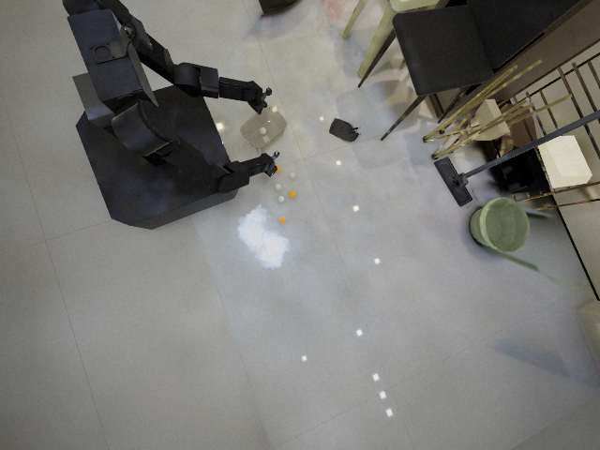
What's the depth of the black chair located at (459, 43) in this frame? Around 3.7 feet.
Estimate the distance between the camera and the grey flat mop located at (444, 164). Around 5.2 feet.
Between the green plastic basin located at (507, 233) and the black chair located at (459, 43), how far is it? Around 3.9 feet.
For the green plastic basin located at (507, 233) and the cream angular block located at (570, 169), whose distance to the camera is larger? The green plastic basin.
Is the gap between the camera and the clear grey plastic tub located at (249, 133) smaller than 10 feet? Write 1 for yes and 0 for no. 1
